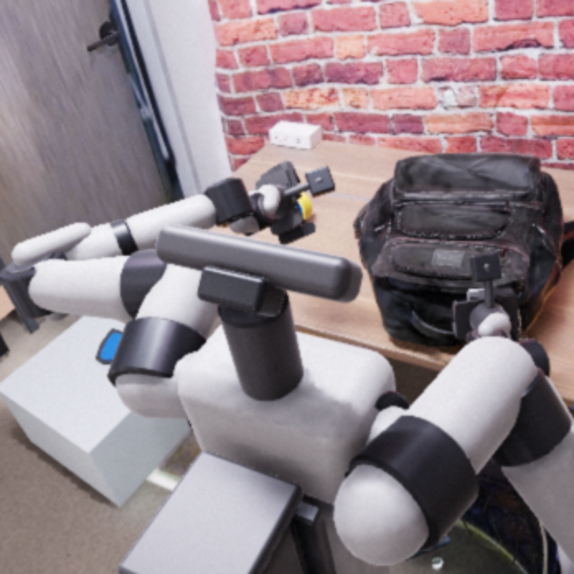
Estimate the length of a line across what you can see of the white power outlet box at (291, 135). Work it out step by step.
Actual span ≈ 15.6 cm
Opposite edges: (269, 132), (321, 139)
Apparent span = √((321 − 269)² + (139 − 132)²) = 52 px
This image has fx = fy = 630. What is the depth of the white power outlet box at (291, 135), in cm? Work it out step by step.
Distance from the camera = focal length × actual span ÷ apparent span = 630 × 15.6 ÷ 52 = 189.0 cm
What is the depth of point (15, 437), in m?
2.250
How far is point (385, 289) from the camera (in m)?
1.150
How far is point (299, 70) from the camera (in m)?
1.778
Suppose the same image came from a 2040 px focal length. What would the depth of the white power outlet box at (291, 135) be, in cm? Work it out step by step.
Distance from the camera = focal length × actual span ÷ apparent span = 2040 × 15.6 ÷ 52 = 612.0 cm
